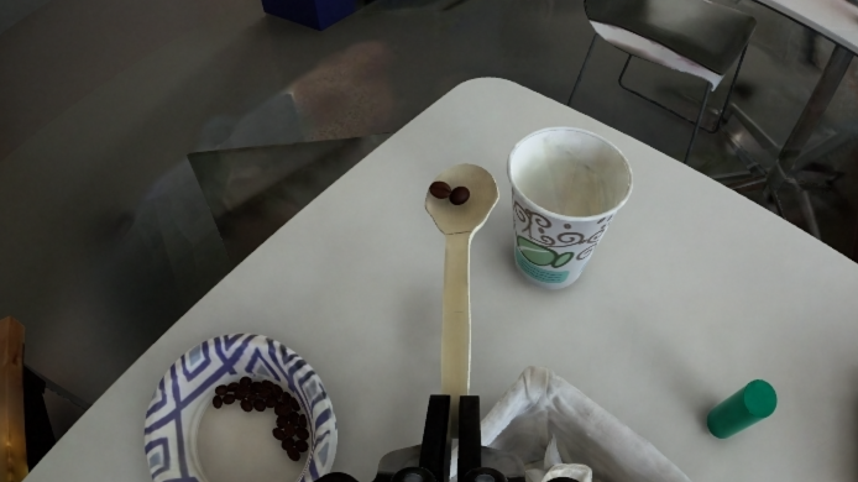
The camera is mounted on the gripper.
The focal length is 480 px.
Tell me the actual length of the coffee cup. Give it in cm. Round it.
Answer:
12 cm
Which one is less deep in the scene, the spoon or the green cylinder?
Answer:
the spoon
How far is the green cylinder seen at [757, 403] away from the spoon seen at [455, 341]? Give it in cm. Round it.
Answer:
23 cm
